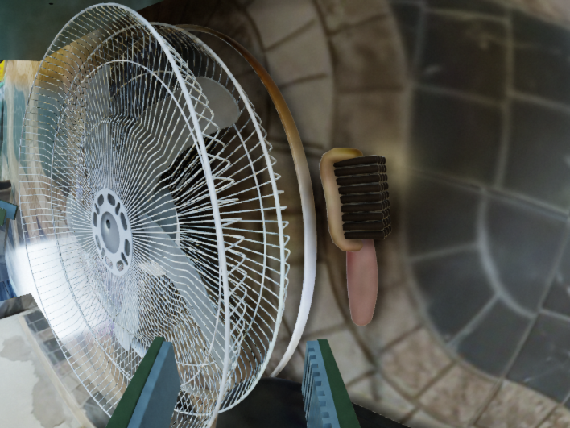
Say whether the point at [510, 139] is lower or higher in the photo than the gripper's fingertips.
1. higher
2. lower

1.

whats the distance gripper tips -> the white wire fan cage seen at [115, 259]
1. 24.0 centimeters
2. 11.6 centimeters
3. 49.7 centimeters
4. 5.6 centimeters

1.

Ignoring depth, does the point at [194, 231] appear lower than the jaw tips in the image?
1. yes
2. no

2.

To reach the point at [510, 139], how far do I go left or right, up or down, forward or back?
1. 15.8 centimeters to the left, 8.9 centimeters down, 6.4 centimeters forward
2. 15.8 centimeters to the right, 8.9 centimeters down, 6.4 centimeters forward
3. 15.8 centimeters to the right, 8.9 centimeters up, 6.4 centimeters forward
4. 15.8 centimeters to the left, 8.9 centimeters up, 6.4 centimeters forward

3.

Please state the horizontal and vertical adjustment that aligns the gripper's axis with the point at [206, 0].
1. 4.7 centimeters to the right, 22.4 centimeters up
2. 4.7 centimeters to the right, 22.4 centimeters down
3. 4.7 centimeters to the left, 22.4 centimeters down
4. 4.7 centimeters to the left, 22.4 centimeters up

4.

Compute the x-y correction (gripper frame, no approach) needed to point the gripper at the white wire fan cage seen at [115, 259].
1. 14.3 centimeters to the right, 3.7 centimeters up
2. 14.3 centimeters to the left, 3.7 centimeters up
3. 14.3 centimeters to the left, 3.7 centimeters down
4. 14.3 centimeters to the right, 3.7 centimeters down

3.

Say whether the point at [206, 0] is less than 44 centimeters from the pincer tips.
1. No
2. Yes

2.

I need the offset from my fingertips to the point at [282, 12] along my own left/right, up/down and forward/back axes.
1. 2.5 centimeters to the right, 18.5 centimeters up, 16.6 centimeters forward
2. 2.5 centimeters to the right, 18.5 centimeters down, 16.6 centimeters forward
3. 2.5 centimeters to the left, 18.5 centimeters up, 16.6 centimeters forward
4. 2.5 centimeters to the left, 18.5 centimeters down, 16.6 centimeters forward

1.

